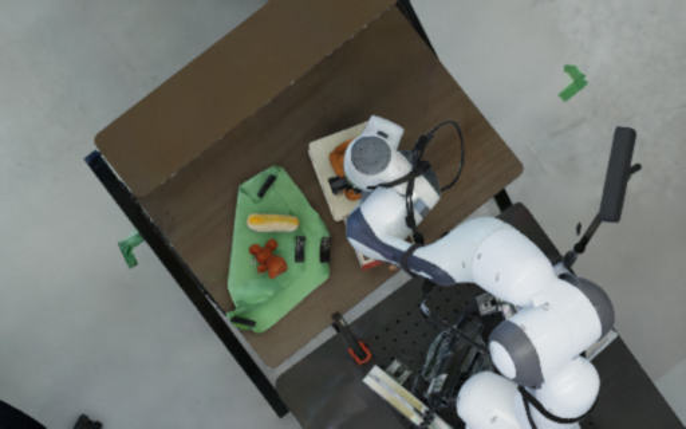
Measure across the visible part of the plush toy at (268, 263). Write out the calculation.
Physical span: about 6.6 cm
Edge pixels: (261, 247), (275, 277)
Span in pixels = sqrt((275 - 261)^2 + (277 - 247)^2) = 33 px
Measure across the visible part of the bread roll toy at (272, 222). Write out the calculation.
Physical span: about 10.0 cm
Edge pixels: (246, 222), (298, 222)
Span in pixels = 298 - 246 = 52 px
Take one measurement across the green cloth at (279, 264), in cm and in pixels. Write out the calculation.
Physical span: about 28.7 cm
Edge pixels: (273, 324), (288, 175)
Span in pixels = sqrt((288 - 273)^2 + (324 - 175)^2) = 150 px
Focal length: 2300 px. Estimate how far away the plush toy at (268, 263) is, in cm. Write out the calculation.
Distance = focal length * physical span / span in pixels = 2300 * 6.6 / 33 = 460.0 cm
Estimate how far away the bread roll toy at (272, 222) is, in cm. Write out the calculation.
Distance = focal length * physical span / span in pixels = 2300 * 10.0 / 52 = 442.3 cm
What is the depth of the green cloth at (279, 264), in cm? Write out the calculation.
Distance = focal length * physical span / span in pixels = 2300 * 28.7 / 150 = 440.1 cm
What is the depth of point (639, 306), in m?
5.162
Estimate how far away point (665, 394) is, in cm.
514.6
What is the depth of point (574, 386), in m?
3.716
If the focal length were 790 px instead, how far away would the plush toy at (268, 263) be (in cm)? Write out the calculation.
Distance = focal length * physical span / span in pixels = 790 * 6.6 / 33 = 158.0 cm
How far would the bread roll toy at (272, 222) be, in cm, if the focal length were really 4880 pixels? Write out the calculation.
Distance = focal length * physical span / span in pixels = 4880 * 10.0 / 52 = 938.5 cm
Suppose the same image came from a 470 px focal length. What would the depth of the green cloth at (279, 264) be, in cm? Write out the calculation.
Distance = focal length * physical span / span in pixels = 470 * 28.7 / 150 = 89.9 cm
